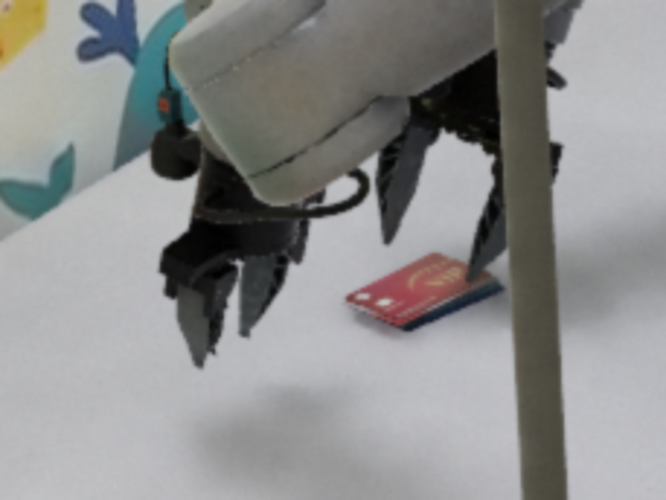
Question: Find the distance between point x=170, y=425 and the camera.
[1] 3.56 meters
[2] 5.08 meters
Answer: 1

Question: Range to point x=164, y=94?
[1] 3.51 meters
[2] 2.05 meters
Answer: 1

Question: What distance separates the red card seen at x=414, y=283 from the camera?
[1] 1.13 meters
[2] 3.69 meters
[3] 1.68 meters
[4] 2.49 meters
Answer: 2

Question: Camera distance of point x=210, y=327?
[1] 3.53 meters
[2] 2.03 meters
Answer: 1

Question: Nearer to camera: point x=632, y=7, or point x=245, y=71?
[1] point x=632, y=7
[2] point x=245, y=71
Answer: 2

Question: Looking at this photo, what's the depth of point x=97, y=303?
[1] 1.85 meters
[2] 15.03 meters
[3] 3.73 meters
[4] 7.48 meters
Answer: 3

